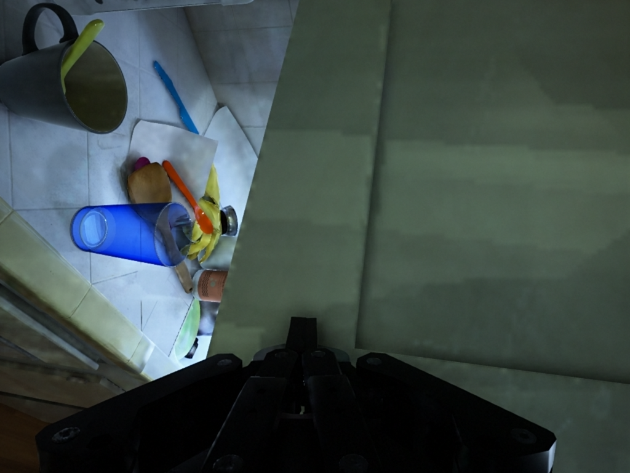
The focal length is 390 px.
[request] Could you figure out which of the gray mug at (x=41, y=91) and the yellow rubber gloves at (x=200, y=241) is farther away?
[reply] the yellow rubber gloves
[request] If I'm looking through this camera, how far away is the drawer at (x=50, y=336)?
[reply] 62.2 cm
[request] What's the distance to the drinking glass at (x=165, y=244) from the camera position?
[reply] 56.4 cm
